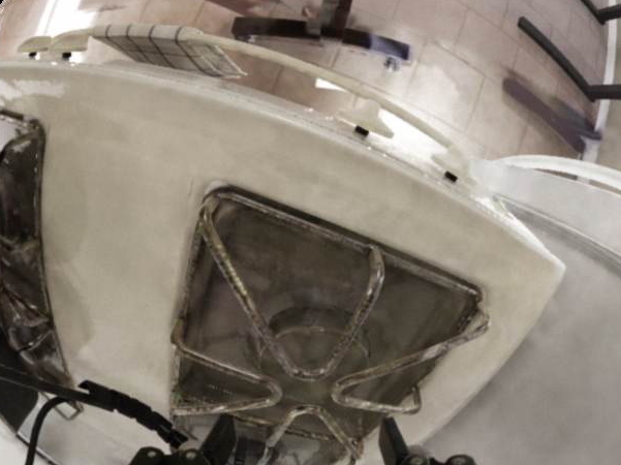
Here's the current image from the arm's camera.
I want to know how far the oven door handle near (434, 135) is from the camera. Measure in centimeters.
~26.5cm

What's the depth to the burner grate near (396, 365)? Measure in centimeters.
~16.2cm

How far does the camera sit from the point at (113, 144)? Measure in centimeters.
~15.0cm

